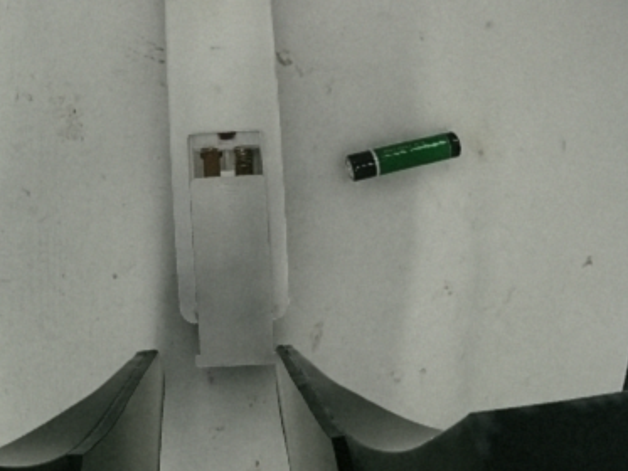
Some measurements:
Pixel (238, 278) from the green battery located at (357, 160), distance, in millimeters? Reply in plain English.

The 3D distance between pixel (238, 278) and the green battery located at (357, 160) comes to 59mm.

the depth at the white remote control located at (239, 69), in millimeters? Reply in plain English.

The depth of the white remote control located at (239, 69) is 158mm.

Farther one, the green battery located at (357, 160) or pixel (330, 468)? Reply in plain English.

Between the green battery located at (357, 160) and pixel (330, 468), the one lying at greater depth is the green battery located at (357, 160).

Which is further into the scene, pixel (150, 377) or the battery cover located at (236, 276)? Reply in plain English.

Of pixel (150, 377) and the battery cover located at (236, 276), the one with the larger depth is the battery cover located at (236, 276).

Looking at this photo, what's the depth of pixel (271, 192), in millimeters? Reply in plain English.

From where the picture was taken, pixel (271, 192) is about 160mm away.

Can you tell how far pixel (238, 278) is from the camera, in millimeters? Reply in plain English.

From the viewpoint of this photo, pixel (238, 278) is 159mm away.

